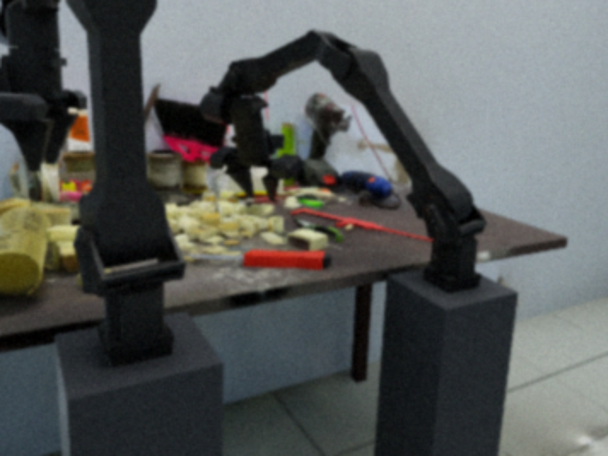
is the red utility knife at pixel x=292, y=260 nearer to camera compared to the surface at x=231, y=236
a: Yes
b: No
a

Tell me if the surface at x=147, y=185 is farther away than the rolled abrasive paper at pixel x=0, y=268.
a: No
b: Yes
a

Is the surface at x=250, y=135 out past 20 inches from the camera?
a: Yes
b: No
a

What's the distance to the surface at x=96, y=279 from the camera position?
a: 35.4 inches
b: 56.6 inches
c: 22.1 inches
c

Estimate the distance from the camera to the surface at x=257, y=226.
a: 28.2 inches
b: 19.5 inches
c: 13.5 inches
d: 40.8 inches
d

